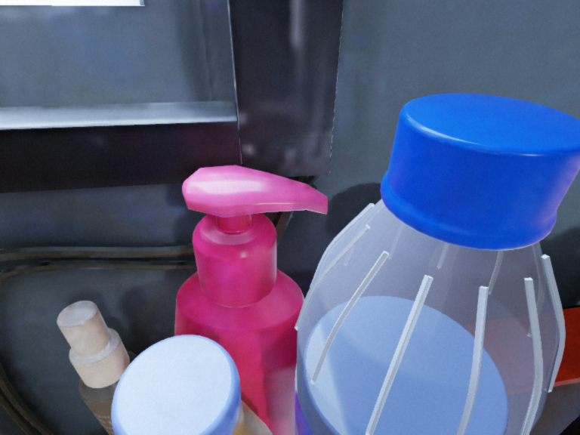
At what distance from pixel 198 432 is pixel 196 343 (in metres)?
0.03

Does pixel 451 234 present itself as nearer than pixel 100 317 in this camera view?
Yes

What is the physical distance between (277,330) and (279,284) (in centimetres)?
1.8

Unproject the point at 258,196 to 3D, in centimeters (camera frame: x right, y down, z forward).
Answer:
(-1.0, -0.7, 10.7)

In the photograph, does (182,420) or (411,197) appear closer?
(411,197)

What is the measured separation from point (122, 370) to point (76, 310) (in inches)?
1.87

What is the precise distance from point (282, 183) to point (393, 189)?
51mm

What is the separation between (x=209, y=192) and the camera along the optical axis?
0.11 meters

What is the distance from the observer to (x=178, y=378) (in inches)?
4.12

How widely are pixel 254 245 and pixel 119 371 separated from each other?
131 mm

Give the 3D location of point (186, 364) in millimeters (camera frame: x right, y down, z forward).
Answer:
(-33, 47, 108)

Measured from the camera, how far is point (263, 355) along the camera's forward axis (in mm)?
138

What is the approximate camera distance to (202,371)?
0.11 metres

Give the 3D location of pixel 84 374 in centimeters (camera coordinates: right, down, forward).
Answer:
(-10.6, 8.2, 17.6)

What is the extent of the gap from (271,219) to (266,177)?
0.06 m

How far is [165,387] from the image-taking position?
0.10m

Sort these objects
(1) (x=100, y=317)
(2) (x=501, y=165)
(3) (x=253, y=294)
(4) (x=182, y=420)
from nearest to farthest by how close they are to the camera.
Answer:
(2) (x=501, y=165) < (4) (x=182, y=420) < (3) (x=253, y=294) < (1) (x=100, y=317)

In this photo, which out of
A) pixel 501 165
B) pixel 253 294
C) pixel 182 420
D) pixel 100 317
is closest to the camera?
pixel 501 165

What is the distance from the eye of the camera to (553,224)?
6.1cm

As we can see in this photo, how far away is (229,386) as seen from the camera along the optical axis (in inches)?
4.06

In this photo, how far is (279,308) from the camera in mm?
135

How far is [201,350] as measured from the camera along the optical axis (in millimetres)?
112

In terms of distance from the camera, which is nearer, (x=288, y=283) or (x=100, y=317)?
(x=288, y=283)
